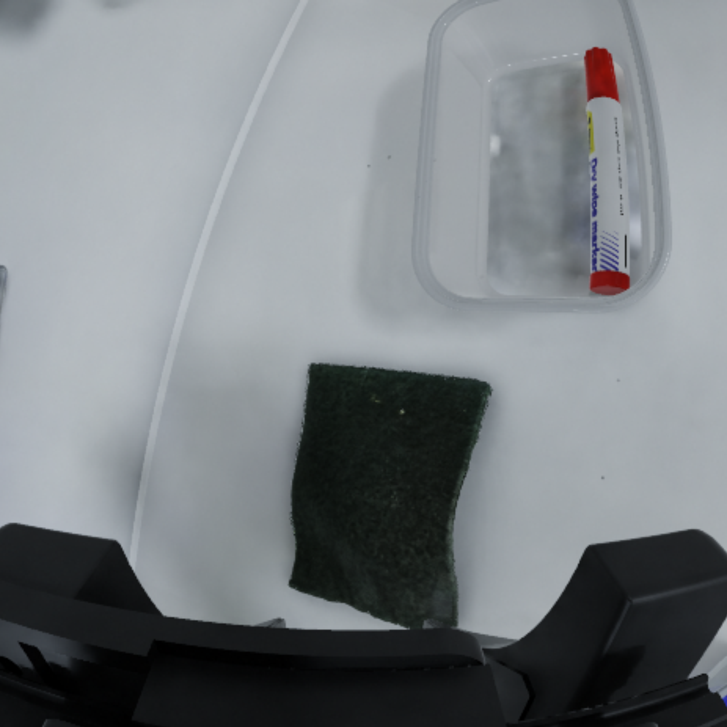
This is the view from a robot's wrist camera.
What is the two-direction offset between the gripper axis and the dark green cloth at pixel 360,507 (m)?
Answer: 0.003 metres to the right and 0.018 metres down
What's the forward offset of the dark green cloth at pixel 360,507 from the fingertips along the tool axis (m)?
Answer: 0.100 metres
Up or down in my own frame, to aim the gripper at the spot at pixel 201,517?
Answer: down
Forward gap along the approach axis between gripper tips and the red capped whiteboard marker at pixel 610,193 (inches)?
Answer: 3.3 inches
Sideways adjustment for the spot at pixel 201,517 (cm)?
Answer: 12.9 centimetres to the left
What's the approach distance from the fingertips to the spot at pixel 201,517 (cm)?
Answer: 19.8 centimetres
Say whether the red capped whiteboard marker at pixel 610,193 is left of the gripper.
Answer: no
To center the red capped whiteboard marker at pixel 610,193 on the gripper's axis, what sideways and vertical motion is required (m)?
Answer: 0.114 metres to the right and 0.146 metres up
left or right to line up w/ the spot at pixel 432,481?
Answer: right
